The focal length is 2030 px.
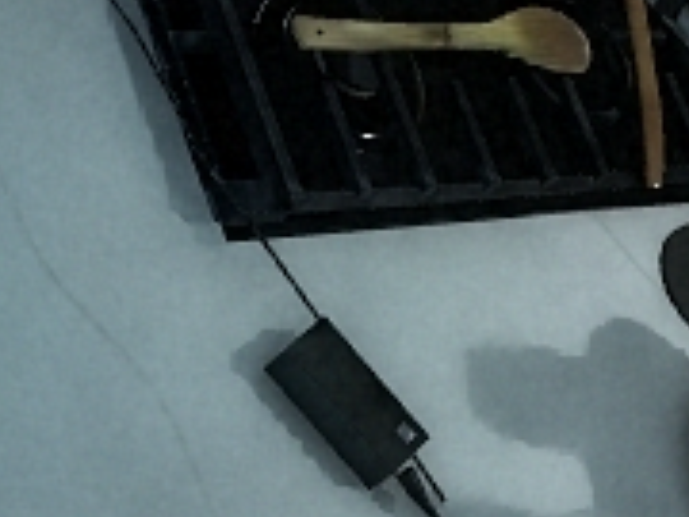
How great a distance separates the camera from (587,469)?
1.472 metres

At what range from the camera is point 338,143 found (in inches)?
57.30

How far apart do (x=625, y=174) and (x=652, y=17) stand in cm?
21.5

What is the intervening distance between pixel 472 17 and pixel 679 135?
198 millimetres

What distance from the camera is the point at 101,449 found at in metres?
1.268

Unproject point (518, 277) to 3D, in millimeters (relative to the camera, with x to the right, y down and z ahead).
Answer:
(131, 14, 1526)

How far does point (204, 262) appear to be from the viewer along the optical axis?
137.7cm

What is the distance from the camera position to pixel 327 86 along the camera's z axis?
4.815 ft

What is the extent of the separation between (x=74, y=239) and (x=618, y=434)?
44.0 cm

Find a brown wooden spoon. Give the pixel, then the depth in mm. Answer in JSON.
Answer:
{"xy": [652, 132], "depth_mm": 1619}

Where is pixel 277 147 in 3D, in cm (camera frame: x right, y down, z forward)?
(-4.6, -7.7, 141.5)

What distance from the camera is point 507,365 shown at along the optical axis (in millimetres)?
1478

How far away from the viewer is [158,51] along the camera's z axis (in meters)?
1.429

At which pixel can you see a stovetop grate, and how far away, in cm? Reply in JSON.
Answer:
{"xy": [587, 147], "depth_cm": 159.1}

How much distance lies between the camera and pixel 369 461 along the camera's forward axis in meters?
1.344

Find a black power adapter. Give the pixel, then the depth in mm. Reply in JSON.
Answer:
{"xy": [319, 361], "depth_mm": 1347}
